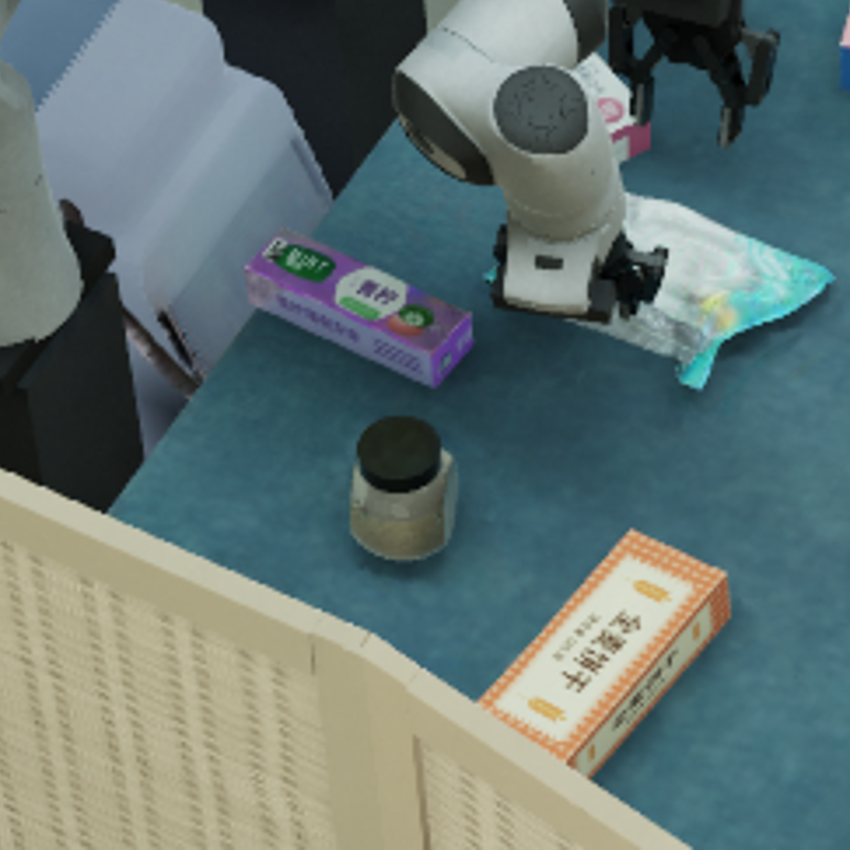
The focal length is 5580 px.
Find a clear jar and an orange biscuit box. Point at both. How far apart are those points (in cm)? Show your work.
Clear jar: at (404, 536), depth ~ 426.4 cm
Orange biscuit box: at (641, 599), depth ~ 420.6 cm
Offset in the image plane ~ 18.6 cm
Depth offset = 426.4 - 420.6 = 5.8 cm
Total distance = sqrt(offset in the image plane**2 + depth offset**2) = sqrt(18.6**2 + 5.8**2) = 19.5 cm
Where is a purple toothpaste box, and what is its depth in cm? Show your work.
Location: (306, 285)
Edges: (255, 259), (463, 356)
Span in the image = sqrt((463 - 255)**2 + (356 - 259)**2) = 230 px
True span ~ 19.0 cm
Distance = focal length * true span / span in the image = 5580 * 19.0 / 230 = 461.0 cm
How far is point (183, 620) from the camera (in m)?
3.12
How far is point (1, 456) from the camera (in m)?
4.54
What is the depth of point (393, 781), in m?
3.09
